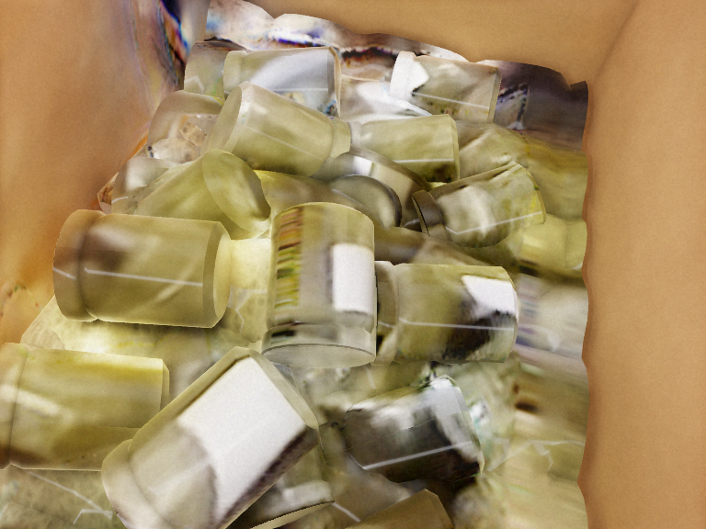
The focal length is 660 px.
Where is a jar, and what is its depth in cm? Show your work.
Position in the image: (223, 423)
Edge pixels: (125, 526), (292, 384)
Apparent size = sqrt((292 - 125)^2 + (526 - 384)^2) = 219 px
Actual size ≈ 12.9 cm
Distance = focal length * actual size / apparent size = 660 * 12.9 / 219 = 38.9 cm
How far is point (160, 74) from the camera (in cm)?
75.0
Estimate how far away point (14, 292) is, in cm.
56.2
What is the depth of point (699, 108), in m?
0.469
